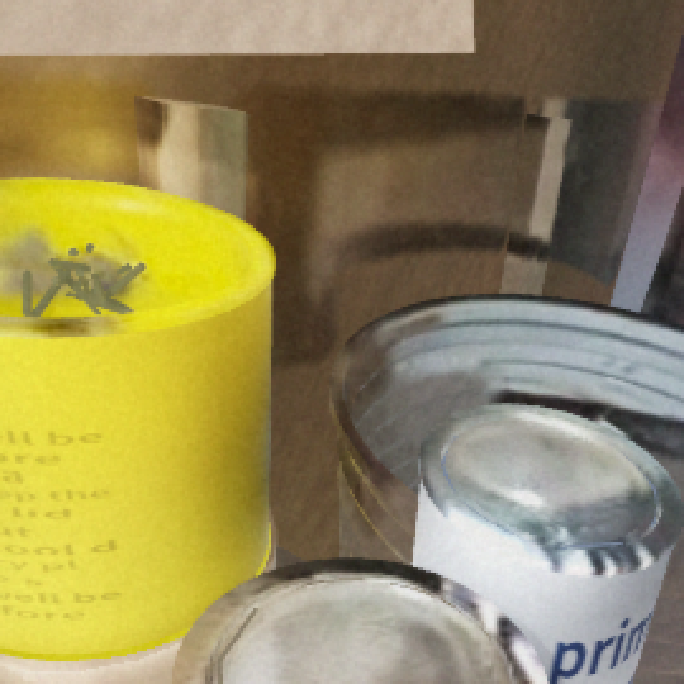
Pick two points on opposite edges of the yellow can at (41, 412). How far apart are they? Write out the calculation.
Physical size: about 20.5 cm
Opposite edges: (41, 177), (41, 660)
Apparent size = 660 - 177 = 483 px
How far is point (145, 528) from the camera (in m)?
0.280
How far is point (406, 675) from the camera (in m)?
0.223
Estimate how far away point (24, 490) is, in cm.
25.6
